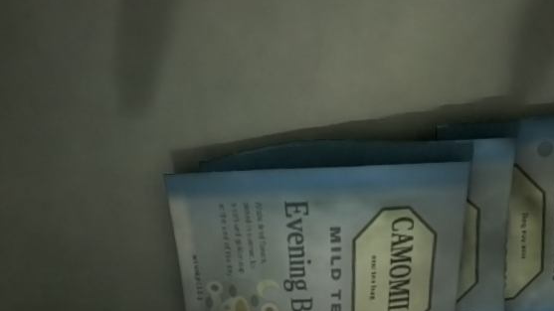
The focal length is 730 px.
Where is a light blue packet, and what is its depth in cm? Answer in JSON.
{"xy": [259, 241], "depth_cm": 19.5}
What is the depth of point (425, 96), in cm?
19.0
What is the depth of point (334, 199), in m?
0.19
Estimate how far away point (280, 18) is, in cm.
18.0
